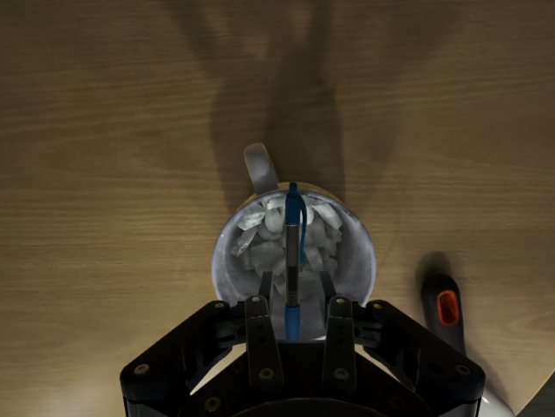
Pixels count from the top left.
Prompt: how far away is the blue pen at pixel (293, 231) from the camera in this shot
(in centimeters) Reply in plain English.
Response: Close to 18.8 cm.

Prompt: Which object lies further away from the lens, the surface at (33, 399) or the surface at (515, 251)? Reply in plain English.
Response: The surface at (33, 399) sits farther back.

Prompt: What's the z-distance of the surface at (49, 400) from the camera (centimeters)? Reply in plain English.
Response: Roughly 34.3 cm from the viewpoint.

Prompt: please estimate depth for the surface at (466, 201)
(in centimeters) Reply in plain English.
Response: About 27.9 cm from the camera.

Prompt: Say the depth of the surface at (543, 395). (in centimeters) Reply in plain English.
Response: About 116.1 cm.

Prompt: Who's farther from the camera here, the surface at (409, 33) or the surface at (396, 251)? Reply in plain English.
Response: The surface at (396, 251) is the more distant one.

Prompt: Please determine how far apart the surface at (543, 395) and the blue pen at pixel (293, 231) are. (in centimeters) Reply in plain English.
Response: roughly 167.3 cm

